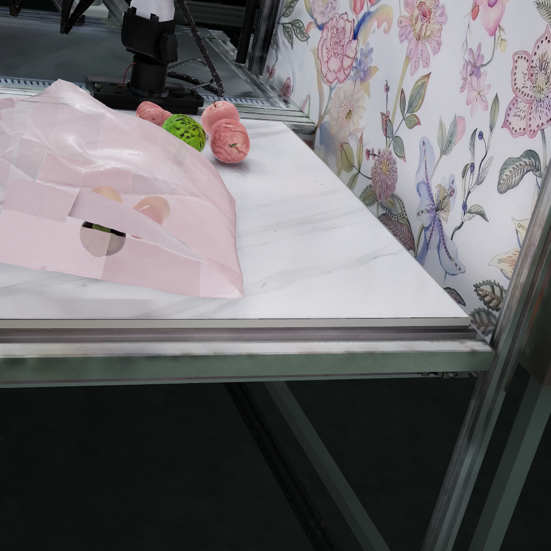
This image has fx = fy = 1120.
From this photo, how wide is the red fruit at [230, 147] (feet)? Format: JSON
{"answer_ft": 0.2}
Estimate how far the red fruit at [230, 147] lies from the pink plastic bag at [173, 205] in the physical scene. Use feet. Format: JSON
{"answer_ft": 1.5}
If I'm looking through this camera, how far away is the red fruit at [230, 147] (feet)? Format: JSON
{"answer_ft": 5.8}
